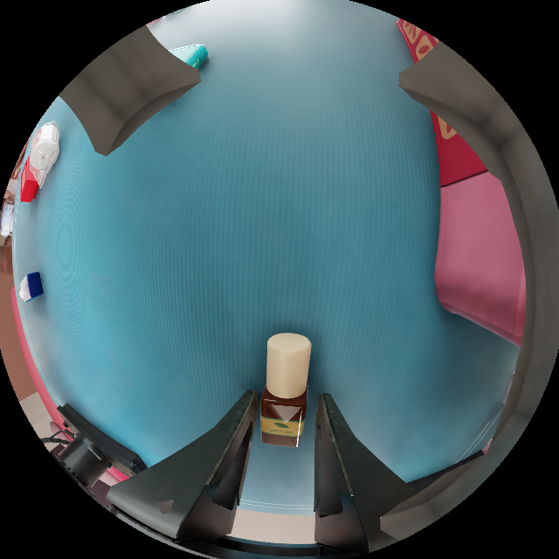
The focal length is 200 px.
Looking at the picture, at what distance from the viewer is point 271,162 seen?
0.07m

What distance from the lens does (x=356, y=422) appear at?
0.09 metres

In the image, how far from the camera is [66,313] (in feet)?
0.34

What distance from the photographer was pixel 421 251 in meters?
0.07

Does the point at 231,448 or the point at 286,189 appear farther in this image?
the point at 286,189

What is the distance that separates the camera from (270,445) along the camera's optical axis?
0.10m

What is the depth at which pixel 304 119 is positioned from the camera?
0.223 ft

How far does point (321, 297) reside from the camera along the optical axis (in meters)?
0.08

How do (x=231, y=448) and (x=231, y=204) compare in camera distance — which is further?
(x=231, y=204)

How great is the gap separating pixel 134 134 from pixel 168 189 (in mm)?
56

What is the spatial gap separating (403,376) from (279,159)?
123 mm

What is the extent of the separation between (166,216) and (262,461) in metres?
0.17

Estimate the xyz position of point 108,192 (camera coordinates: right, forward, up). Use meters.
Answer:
(-0.106, 0.082, 0.054)

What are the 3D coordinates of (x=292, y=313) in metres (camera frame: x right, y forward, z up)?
(0.005, 0.083, -0.014)

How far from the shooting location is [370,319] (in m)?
0.08

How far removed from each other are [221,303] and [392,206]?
8.6 centimetres
